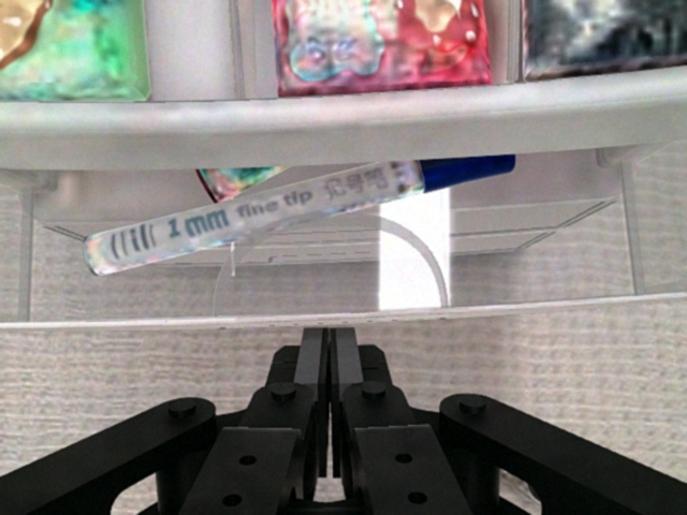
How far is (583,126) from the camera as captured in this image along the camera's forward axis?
0.132 m

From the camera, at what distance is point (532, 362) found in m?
0.320

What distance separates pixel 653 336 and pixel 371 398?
0.882 feet

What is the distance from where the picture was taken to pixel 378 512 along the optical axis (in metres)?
0.072

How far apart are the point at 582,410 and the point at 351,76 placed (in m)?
0.254

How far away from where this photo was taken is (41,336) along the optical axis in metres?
0.323

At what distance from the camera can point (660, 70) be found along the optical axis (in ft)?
0.400

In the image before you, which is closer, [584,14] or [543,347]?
[584,14]

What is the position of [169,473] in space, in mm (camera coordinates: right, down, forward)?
(-31, 38, 104)

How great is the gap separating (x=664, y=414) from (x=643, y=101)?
0.252 m

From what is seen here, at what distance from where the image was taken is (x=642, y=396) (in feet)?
1.041

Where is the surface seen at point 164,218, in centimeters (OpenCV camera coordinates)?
(-5.7, -1.2, 18.6)

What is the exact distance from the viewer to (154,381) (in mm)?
319

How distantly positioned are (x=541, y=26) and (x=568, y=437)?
9.3 cm

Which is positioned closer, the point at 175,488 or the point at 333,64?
the point at 175,488

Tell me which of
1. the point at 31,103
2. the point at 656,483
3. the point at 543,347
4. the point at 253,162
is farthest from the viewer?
the point at 543,347

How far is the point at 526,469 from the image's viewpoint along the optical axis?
9.3cm
